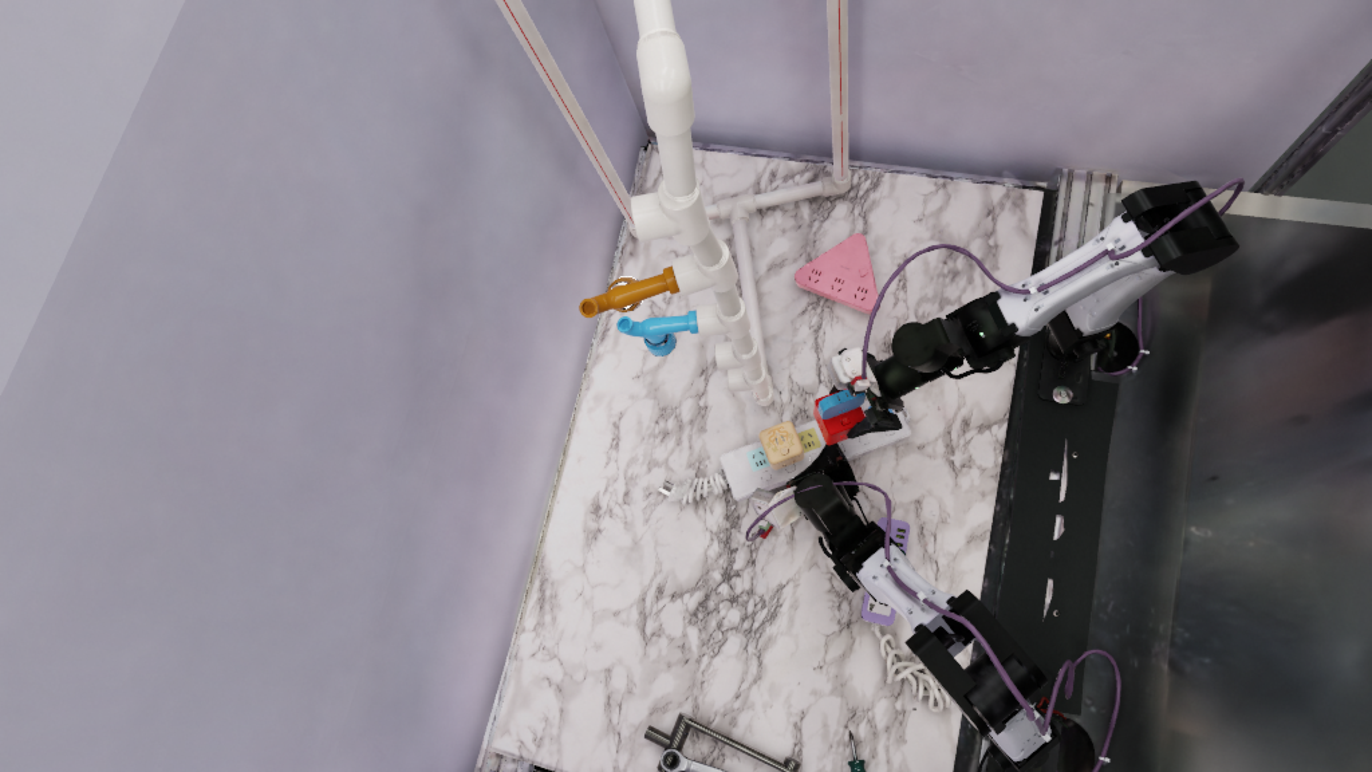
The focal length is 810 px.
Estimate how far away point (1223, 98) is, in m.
1.154
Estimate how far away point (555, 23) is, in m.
1.132
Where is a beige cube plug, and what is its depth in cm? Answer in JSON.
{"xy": [785, 445], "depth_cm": 126.3}
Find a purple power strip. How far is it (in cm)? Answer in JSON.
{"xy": [884, 615], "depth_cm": 122.4}
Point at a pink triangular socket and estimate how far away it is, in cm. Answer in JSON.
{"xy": [846, 286], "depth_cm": 137.3}
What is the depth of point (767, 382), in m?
1.239
